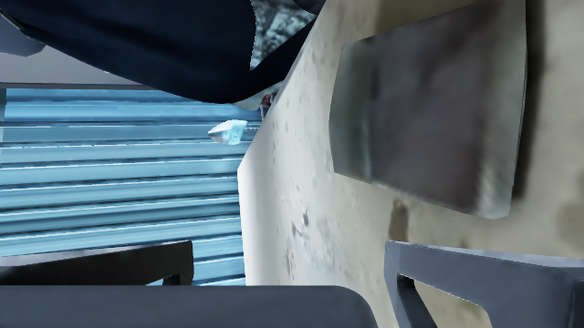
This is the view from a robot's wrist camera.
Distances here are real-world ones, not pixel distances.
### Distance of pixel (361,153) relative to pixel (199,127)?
1252 mm.

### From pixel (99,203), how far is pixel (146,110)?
408 mm.

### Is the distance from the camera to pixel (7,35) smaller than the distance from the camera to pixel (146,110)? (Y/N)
Y.

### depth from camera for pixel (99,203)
1211 mm.

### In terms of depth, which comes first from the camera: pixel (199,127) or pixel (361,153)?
Pixel (361,153).

